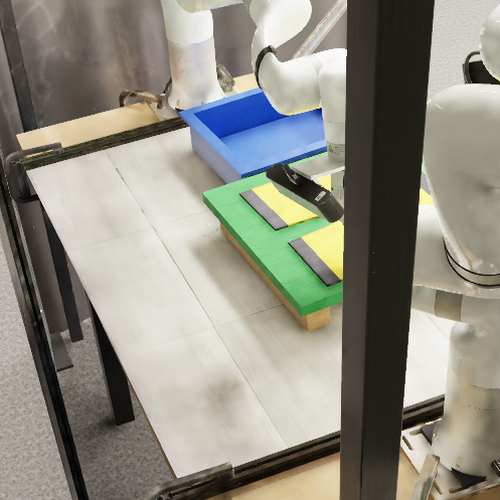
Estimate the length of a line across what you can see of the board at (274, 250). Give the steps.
Physical size ≈ 12.6 cm
Opposite edges: (253, 268), (311, 219)
Size in the image = sqrt((311 - 253)^2 + (268 - 219)^2) = 76 px
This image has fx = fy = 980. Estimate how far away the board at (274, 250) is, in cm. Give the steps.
Distance from the camera = focal length * physical size / size in the image = 980 * 12.6 / 76 = 162.5 cm
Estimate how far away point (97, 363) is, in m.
2.695
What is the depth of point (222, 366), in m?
1.476
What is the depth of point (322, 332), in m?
1.515
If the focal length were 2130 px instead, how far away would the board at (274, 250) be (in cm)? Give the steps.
Distance from the camera = focal length * physical size / size in the image = 2130 * 12.6 / 76 = 353.1 cm
